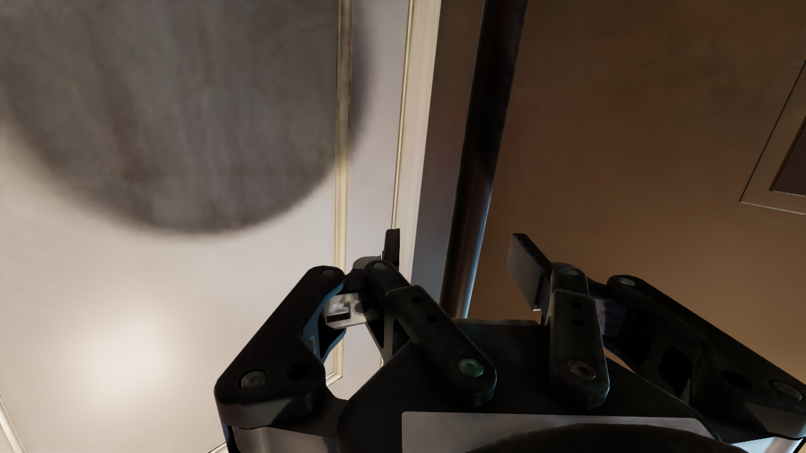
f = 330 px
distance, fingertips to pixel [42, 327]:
0.38 m.
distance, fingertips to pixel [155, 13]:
0.33 m.
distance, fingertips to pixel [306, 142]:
0.32 m.
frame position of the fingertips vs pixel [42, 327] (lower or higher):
Higher.
